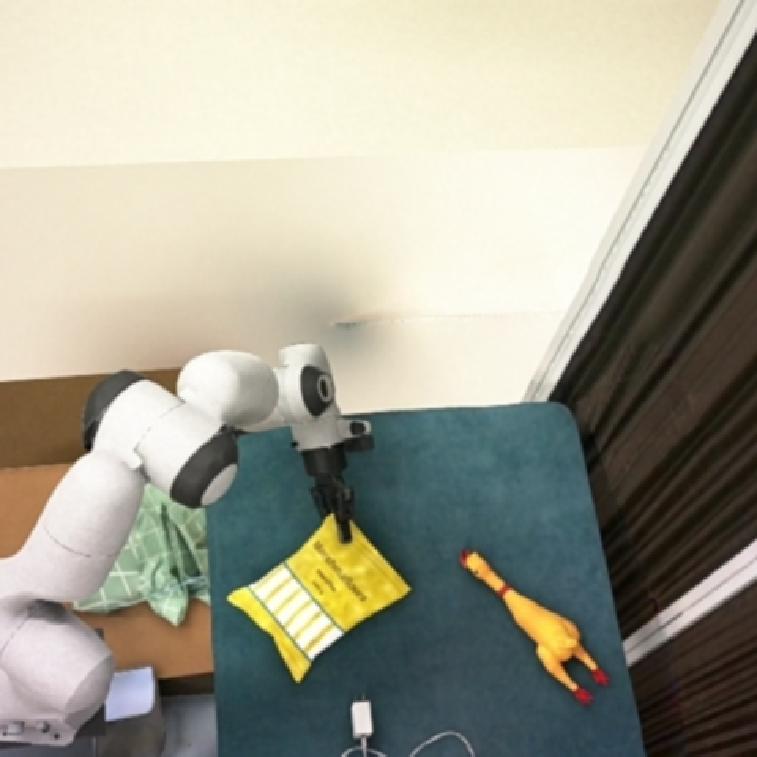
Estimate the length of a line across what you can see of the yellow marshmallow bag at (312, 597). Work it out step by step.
True span: about 22.7 cm
Edges: (270, 633), (373, 548)
Span in the image = sqrt((373 - 270)^2 + (633 - 548)^2) = 134 px
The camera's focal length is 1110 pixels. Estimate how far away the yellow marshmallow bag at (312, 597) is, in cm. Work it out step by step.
Distance from the camera = focal length * true span / span in the image = 1110 * 22.7 / 134 = 188.0 cm
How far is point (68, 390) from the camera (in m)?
2.221
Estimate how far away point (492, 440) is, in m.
2.121
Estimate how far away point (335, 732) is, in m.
1.833
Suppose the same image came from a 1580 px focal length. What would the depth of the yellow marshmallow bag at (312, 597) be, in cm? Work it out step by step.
Distance from the camera = focal length * true span / span in the image = 1580 * 22.7 / 134 = 267.7 cm
